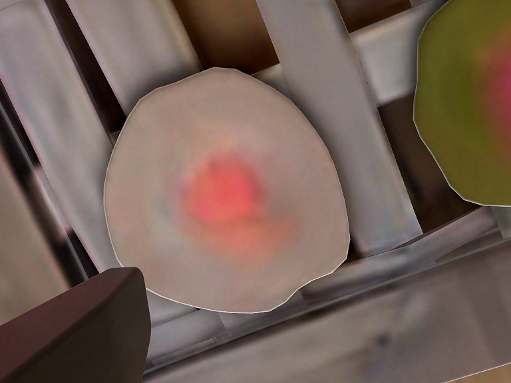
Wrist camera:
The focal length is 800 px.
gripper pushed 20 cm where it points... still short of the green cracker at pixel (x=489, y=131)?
no

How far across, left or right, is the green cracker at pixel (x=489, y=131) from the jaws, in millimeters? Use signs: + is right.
26

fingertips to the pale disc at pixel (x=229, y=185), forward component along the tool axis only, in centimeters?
9.6

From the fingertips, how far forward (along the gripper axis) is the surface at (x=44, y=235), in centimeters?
9.4

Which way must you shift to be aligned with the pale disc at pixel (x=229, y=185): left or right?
left

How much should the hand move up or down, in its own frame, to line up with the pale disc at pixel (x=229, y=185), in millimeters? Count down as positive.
22

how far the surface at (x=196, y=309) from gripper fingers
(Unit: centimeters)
12.3

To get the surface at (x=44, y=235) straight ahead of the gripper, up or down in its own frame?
down

